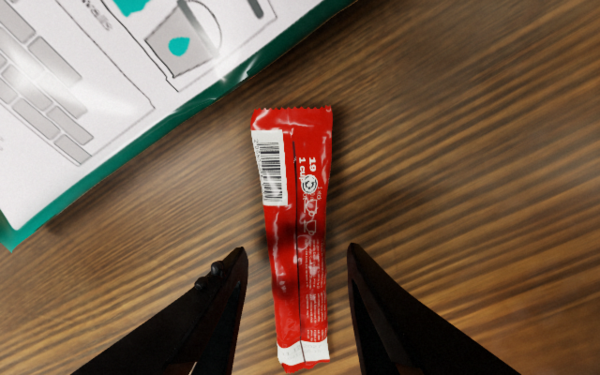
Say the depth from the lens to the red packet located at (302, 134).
about 0.081 m
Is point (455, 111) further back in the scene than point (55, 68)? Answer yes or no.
yes
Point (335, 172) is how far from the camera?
about 0.096 m
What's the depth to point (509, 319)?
about 0.122 m
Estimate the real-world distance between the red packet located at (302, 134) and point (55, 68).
about 0.077 m
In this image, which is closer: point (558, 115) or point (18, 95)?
point (18, 95)
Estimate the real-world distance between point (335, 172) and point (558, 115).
about 0.096 m
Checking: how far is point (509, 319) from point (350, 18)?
about 0.181 m
